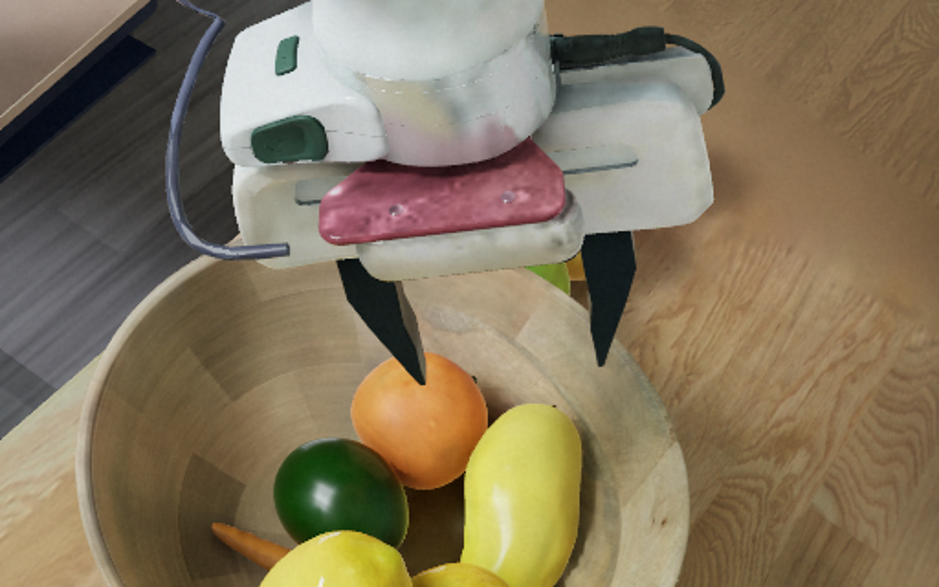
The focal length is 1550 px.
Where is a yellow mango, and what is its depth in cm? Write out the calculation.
Position in the image: (507, 534)
Edge pixels: (464, 492), (579, 497)
Apparent size = sqrt((579 - 464)^2 + (497 - 492)^2) = 115 px
Physical size ≈ 6.3 cm
Distance = focal length * physical size / apparent size = 1550 * 6.3 / 115 = 84.9 cm
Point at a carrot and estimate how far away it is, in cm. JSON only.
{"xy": [248, 542], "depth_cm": 83.1}
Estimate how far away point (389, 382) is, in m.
0.85
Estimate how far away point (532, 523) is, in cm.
82.2
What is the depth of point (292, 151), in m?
0.60
